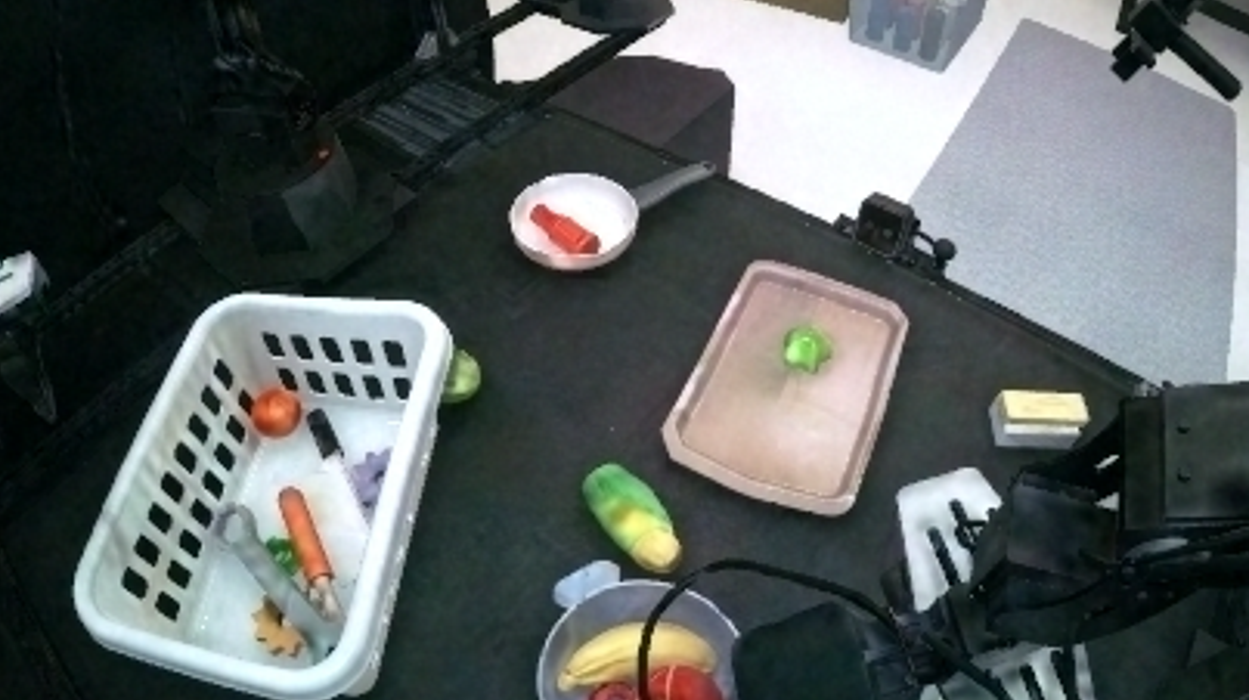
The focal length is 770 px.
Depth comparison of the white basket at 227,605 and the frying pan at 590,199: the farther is the frying pan.
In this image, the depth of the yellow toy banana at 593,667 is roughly 40.8 centimetres.
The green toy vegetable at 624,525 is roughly 4.0 centimetres across.
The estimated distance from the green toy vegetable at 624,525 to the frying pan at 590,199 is 35.5 centimetres.
